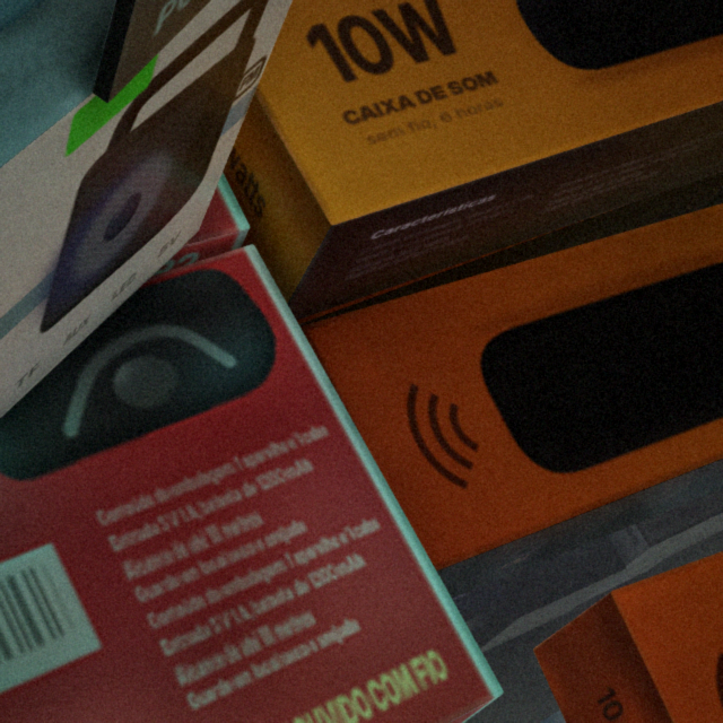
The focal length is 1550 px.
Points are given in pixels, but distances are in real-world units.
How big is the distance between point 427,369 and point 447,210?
0.130 feet

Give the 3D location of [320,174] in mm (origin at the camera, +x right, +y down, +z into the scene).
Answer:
(-8, -38, 318)

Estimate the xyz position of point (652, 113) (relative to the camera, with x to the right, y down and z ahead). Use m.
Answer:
(0.067, -0.057, 0.356)

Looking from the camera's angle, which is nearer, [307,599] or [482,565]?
[307,599]

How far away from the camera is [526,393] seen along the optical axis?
362mm

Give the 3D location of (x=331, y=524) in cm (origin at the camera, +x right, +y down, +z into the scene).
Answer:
(-0.6, 3.3, 30.8)

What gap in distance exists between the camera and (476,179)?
1.084 feet

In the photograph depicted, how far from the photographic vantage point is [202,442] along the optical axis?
0.308 m

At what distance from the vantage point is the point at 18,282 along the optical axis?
0.807 feet

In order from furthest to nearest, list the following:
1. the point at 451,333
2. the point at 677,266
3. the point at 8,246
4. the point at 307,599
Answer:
the point at 677,266 > the point at 451,333 > the point at 307,599 > the point at 8,246

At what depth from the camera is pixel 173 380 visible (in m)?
0.312

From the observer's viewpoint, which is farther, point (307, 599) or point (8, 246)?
point (307, 599)

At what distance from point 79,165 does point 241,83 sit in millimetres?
54

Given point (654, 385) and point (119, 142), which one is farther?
point (654, 385)

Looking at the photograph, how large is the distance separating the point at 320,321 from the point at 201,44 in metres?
0.120

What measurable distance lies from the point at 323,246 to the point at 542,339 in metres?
0.074

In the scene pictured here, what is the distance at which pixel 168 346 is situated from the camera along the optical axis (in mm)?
315

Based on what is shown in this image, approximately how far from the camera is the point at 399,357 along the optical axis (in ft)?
1.167

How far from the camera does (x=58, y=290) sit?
0.882 ft

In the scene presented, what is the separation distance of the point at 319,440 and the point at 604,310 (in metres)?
0.099

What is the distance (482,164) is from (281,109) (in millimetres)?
45

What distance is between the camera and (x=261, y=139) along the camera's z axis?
326 mm

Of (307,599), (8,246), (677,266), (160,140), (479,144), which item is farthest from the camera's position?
(677,266)
